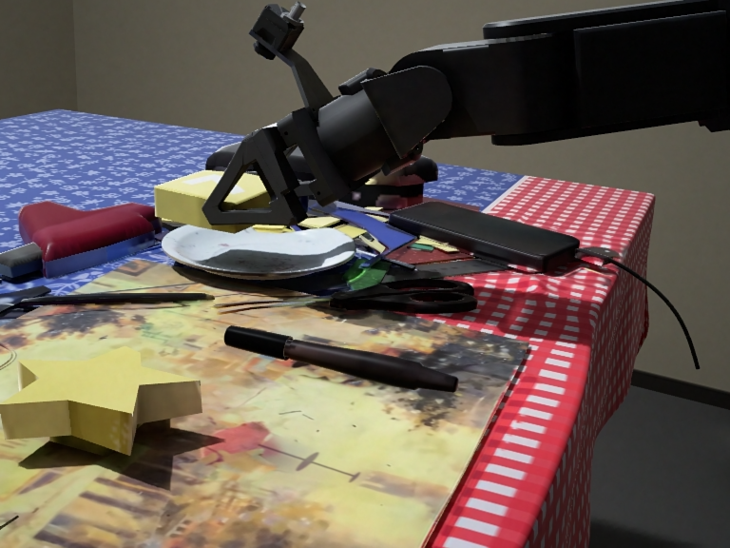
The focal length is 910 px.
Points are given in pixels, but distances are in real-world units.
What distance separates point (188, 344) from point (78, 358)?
67 millimetres

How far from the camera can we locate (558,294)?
0.71m

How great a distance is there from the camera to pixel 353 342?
59.0 centimetres

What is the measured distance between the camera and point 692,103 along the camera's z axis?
585 mm

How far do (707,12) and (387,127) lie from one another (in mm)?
214

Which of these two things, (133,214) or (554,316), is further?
(133,214)

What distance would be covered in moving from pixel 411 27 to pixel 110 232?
5.669 ft

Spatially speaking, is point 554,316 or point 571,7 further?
point 571,7

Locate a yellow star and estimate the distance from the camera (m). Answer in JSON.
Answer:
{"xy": [98, 419], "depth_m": 0.425}

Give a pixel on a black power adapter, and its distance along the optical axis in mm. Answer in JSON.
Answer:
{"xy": [511, 235], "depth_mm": 792}

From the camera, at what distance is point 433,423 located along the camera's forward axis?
49.5 cm

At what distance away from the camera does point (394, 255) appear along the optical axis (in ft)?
2.54

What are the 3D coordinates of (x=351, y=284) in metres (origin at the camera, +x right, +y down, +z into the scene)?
(-0.010, 0.008, 0.688)

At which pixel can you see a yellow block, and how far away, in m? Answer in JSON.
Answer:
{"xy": [197, 189], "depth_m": 0.666}

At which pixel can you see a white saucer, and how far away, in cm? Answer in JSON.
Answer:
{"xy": [325, 249], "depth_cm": 75.1}

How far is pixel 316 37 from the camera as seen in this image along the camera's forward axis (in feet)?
8.03

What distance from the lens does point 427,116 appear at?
58.1 cm

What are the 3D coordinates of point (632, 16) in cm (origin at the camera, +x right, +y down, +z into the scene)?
(16.8, -16.2, 57.1)

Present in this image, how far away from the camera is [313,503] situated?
0.42m

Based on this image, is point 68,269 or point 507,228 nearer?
point 68,269

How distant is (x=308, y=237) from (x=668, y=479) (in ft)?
4.50
